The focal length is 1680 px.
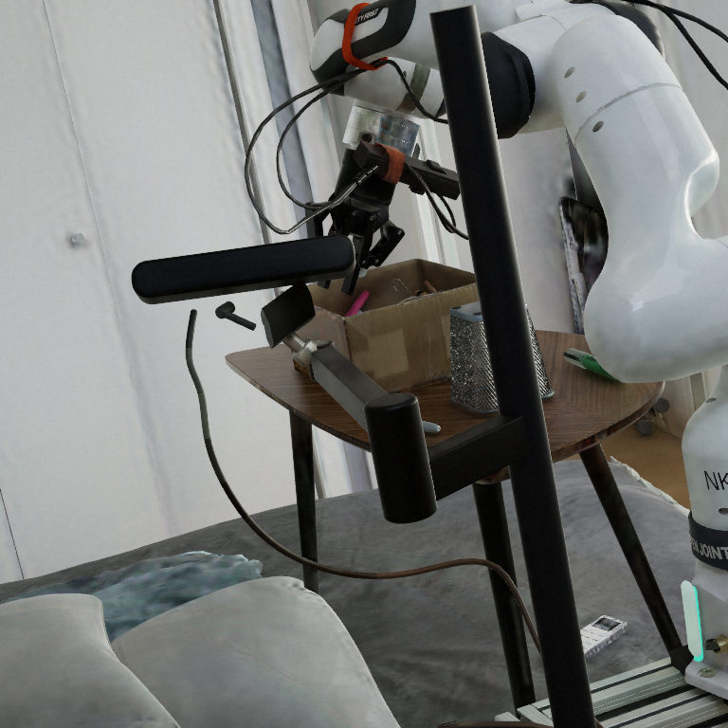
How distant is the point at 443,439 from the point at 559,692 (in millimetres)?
629

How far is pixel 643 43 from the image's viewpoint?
4.995 feet

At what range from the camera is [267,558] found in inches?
115.76

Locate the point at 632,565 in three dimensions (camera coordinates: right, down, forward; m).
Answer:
(0.339, 0.254, 2.123)

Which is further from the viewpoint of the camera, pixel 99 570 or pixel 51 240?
pixel 51 240

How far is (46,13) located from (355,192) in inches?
79.08

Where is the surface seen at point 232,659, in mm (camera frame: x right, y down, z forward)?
(-165, 372, 2117)

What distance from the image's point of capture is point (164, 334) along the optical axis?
4.082 meters

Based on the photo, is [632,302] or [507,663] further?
[507,663]

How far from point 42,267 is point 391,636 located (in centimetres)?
179.9

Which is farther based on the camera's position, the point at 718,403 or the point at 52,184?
the point at 52,184

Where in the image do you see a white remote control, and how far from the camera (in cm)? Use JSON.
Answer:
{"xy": [597, 636], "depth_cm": 237.1}

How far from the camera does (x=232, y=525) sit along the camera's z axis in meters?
3.174

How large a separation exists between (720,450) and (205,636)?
97.6cm

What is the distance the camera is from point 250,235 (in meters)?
4.080

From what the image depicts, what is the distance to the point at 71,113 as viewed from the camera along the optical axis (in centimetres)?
392.9

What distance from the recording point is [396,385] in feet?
6.584

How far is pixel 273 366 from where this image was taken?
2244 millimetres
